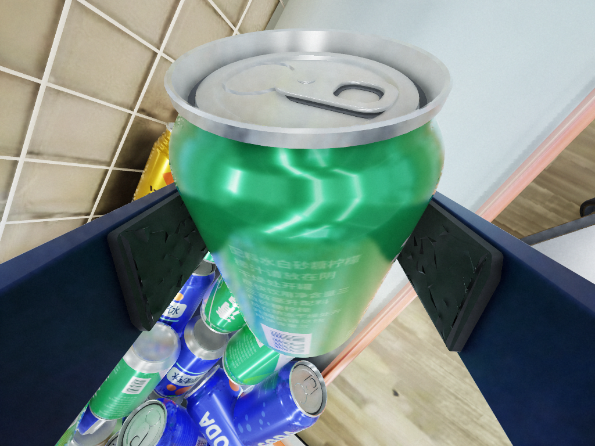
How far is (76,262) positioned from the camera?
0.128 ft

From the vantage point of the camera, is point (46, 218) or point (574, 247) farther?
point (574, 247)

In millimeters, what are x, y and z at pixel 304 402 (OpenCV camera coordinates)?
(7, 193, 260)

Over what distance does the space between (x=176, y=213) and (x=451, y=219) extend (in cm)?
6.8

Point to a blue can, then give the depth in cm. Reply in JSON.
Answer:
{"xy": [293, 405], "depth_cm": 25.1}

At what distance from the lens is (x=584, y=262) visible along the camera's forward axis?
65.9 cm

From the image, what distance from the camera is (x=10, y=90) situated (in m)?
0.163

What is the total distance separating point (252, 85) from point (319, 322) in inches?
2.57

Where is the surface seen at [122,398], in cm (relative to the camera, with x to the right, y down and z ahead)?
(-19.3, 19.3, 26.6)

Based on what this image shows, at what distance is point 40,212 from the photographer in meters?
0.227

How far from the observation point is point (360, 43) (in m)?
0.064

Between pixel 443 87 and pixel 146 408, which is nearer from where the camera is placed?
pixel 443 87

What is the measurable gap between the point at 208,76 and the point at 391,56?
1.76 inches

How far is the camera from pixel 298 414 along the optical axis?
9.85 inches

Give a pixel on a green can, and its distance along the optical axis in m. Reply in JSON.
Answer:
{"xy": [259, 148], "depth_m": 0.036}

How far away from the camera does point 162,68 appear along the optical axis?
9.18 inches

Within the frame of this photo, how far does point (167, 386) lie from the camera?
1.041 feet

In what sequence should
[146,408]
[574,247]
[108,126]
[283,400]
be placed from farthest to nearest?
[574,247] → [146,408] → [283,400] → [108,126]

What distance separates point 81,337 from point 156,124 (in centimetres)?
28.3
